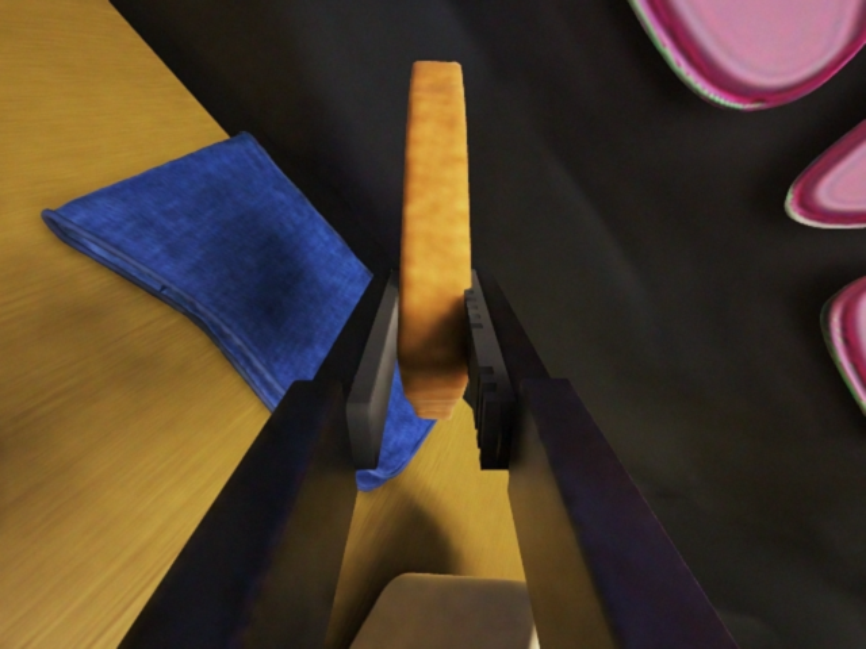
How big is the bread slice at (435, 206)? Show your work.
True span ≈ 11.8 cm
Opposite edges: (430, 419), (440, 62)
Apparent span = √((440 − 430)² + (419 − 62)²) = 357 px
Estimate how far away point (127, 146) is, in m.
0.33
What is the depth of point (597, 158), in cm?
20.9
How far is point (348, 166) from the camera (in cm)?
42.1
